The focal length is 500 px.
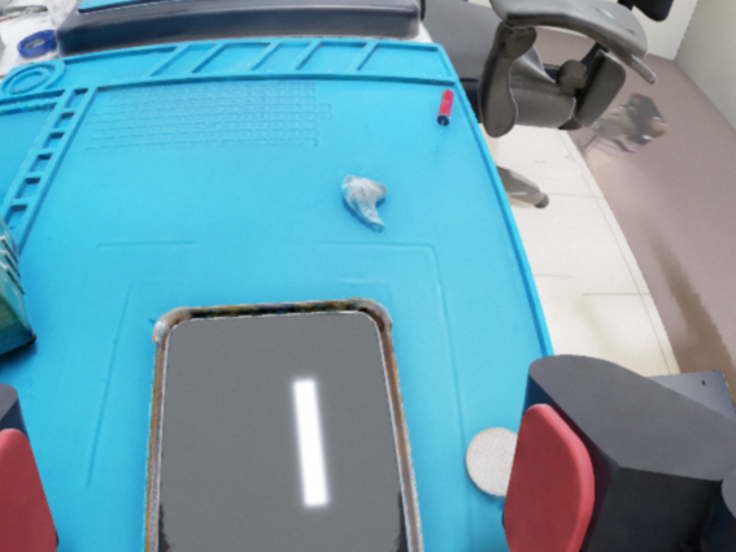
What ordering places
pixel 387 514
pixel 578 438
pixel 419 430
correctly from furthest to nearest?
pixel 419 430 → pixel 387 514 → pixel 578 438

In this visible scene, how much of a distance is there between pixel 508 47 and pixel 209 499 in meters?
0.827

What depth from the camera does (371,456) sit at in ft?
0.472

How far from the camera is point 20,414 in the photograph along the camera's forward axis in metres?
0.079

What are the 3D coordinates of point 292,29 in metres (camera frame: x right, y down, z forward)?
(-0.046, -0.174, 0.322)

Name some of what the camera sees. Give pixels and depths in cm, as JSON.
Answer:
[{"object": "smartphone", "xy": [256, 413], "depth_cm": 14.7}]

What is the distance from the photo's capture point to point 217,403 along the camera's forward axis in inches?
5.80

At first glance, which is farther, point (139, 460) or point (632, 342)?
point (632, 342)

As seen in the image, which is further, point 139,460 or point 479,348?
point 479,348

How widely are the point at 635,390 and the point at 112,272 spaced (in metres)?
0.186

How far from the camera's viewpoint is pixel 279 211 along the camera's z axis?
21.6 centimetres

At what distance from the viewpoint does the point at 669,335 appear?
4.279 ft

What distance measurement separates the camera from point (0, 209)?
196 millimetres

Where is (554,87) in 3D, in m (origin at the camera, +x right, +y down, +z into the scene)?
(0.403, -0.393, 0.968)

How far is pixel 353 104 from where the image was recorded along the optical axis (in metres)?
0.274

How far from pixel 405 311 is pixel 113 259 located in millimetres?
121

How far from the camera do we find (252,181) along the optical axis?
226mm

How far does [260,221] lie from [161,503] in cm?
12.4
